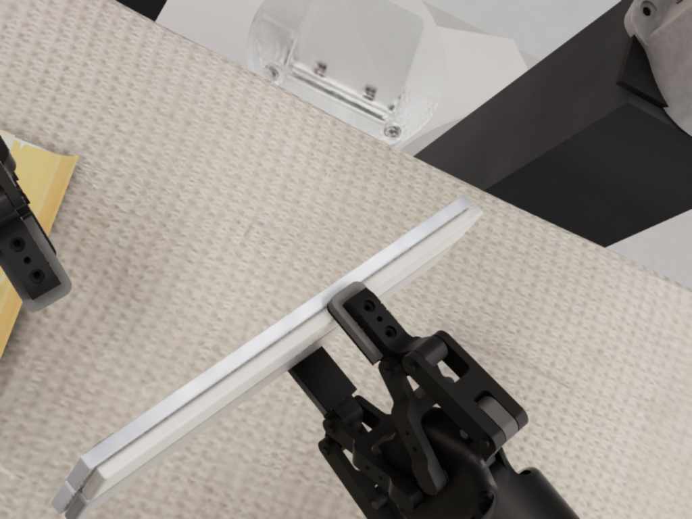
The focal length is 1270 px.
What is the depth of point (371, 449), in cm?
64.2
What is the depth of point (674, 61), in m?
1.026
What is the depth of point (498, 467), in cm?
59.5
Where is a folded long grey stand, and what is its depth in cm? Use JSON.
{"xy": [126, 447], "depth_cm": 54.2}
